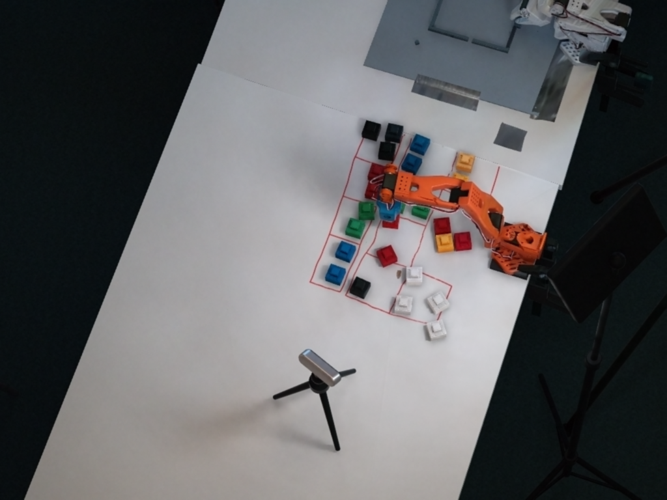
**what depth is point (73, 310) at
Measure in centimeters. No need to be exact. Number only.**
514

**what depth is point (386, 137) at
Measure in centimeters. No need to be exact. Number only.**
444

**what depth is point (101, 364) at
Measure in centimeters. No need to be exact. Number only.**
428

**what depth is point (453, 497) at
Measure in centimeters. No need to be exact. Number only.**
416

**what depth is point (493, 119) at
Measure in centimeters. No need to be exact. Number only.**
446

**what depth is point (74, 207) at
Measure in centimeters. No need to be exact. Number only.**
524

